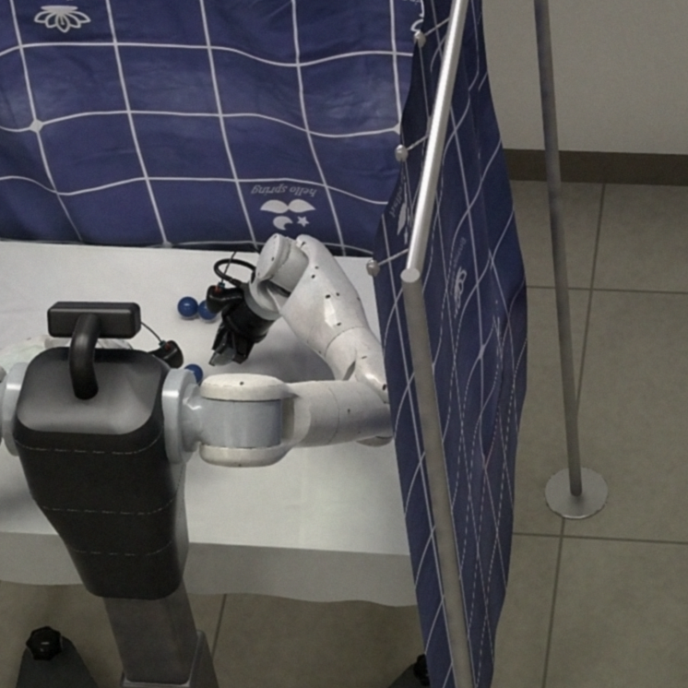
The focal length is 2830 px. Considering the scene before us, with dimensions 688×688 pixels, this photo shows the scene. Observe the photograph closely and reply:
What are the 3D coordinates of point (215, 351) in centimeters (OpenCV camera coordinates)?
(-20.3, 1.2, 445.6)

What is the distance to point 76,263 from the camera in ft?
15.526

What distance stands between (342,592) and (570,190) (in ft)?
5.223

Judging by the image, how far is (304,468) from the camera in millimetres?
4401

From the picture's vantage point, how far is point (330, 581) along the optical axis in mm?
4353

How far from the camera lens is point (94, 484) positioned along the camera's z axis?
3874 millimetres

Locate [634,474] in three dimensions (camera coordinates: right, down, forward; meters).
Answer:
(0.540, 0.242, 5.250)

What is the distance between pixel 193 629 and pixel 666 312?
5.048 ft

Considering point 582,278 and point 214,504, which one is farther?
point 582,278

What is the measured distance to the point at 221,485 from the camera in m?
4.396

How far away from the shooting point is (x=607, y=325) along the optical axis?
5490 millimetres

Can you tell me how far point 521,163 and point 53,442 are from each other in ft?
6.911

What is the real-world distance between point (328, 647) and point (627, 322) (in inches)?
36.33

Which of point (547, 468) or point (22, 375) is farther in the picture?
point (547, 468)

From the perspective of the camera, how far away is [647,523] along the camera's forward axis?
16.980 feet

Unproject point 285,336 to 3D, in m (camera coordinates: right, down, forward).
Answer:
(-0.095, -0.013, 4.580)

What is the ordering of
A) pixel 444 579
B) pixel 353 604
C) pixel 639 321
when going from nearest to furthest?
pixel 444 579 → pixel 353 604 → pixel 639 321

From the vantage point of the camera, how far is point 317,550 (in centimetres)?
429.9

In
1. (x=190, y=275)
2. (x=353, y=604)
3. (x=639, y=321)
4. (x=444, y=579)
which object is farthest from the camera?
(x=639, y=321)

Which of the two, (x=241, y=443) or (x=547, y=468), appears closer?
(x=241, y=443)

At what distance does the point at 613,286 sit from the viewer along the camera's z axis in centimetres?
555.2

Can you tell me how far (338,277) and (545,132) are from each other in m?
0.481

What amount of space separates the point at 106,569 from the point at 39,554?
39.0cm
